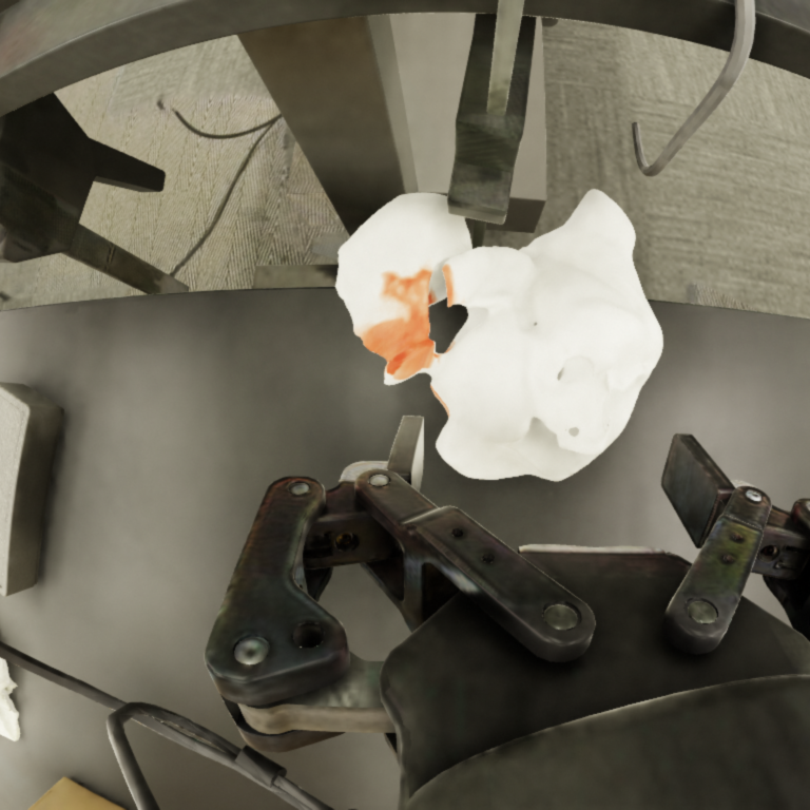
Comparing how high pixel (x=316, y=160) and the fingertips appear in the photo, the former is higher.
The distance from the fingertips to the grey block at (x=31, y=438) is 270 millimeters.
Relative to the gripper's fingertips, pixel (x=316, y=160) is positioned 159 millimeters left, 124 millimeters up and 261 millimeters forward.
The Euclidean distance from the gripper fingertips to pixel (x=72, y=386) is 266 millimeters.
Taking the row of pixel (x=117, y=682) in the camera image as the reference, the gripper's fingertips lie above it.
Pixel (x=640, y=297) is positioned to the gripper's right.
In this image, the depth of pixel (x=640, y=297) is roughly 159 millimeters.
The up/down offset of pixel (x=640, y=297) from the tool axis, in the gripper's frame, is 50 millimeters up.
